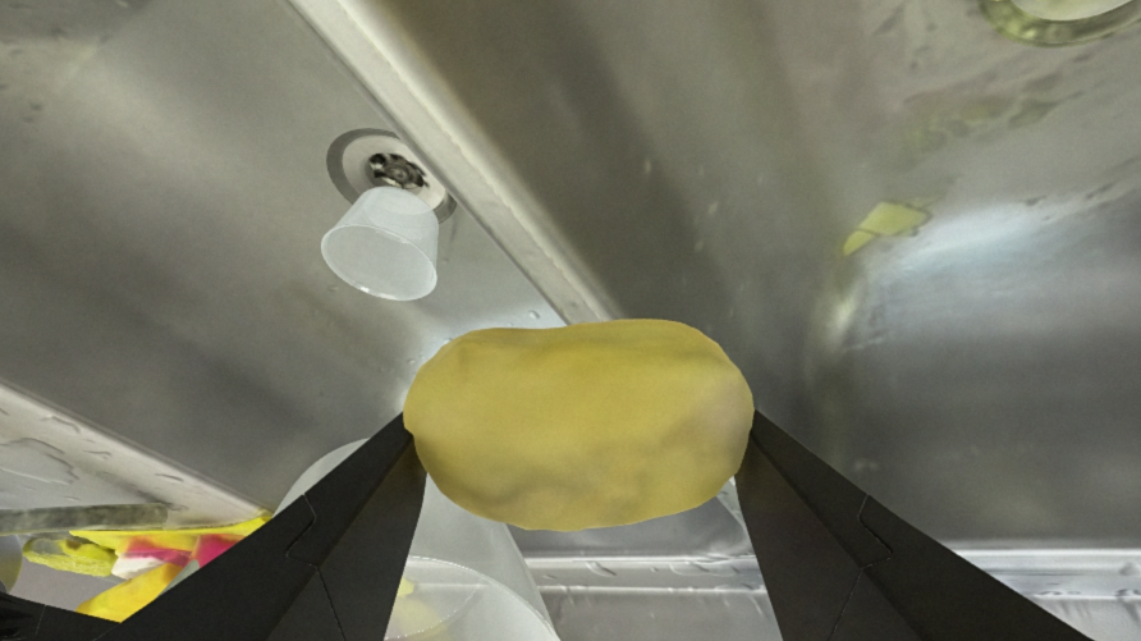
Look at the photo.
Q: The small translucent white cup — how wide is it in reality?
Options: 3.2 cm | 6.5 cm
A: 6.5 cm
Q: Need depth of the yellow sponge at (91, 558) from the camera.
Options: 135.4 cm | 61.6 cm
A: 61.6 cm
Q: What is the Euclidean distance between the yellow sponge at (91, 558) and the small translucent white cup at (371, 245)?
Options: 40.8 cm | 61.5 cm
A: 40.8 cm
